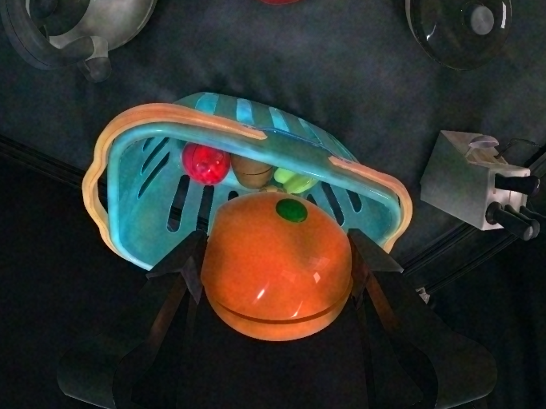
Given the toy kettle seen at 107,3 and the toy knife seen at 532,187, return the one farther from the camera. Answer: The toy knife, I'd say.
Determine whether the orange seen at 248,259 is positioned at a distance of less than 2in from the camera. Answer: No
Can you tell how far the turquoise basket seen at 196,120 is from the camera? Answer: The depth is 156mm.
